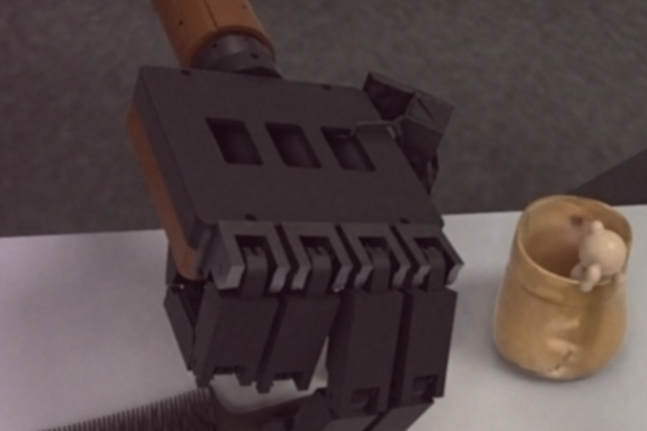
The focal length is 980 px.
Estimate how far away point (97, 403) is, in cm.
53.9
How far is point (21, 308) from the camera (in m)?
0.583
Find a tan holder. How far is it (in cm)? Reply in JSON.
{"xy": [549, 297], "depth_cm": 54.2}
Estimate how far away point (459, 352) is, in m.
0.589
